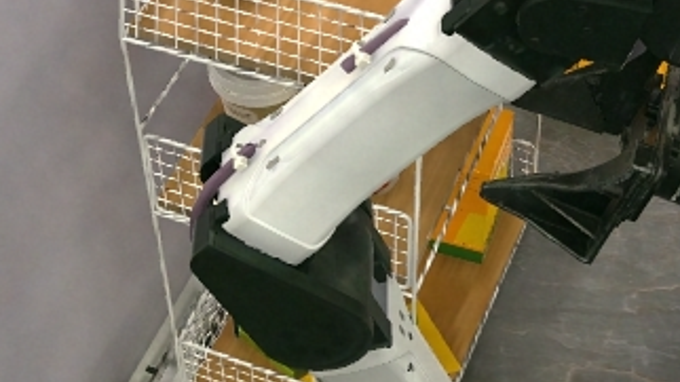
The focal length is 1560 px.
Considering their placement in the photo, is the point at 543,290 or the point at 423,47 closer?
the point at 423,47

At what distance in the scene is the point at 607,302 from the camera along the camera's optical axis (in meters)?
1.312

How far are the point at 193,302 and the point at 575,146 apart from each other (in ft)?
1.227

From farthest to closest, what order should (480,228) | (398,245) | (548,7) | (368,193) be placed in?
1. (480,228)
2. (398,245)
3. (368,193)
4. (548,7)

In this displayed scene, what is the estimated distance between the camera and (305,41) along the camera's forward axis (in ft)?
3.051

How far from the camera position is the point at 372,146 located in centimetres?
75.0

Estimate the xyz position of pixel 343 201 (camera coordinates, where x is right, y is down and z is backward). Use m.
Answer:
(0.002, 0.005, -0.781)

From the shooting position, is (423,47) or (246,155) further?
(246,155)

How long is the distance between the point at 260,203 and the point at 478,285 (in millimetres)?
557

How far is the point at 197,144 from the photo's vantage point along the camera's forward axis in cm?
110.0

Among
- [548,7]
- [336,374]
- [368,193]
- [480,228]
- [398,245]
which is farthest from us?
[480,228]

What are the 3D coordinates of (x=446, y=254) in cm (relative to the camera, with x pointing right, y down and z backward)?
(9.0, 5.4, -132.8)

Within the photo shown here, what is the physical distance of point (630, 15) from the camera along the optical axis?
661 millimetres

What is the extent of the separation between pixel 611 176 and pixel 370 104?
24.8 centimetres

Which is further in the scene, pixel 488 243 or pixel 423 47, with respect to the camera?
pixel 488 243

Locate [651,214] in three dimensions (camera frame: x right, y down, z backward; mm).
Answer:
(272, 20, -1373)

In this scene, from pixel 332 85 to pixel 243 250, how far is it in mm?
101

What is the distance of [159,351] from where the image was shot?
133.5 cm

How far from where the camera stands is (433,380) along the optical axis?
93.1cm

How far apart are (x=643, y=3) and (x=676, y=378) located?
2.162 feet

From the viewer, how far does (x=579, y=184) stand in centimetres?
94.6

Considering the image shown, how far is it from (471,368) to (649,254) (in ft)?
0.642

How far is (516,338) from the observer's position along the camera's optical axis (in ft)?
4.231
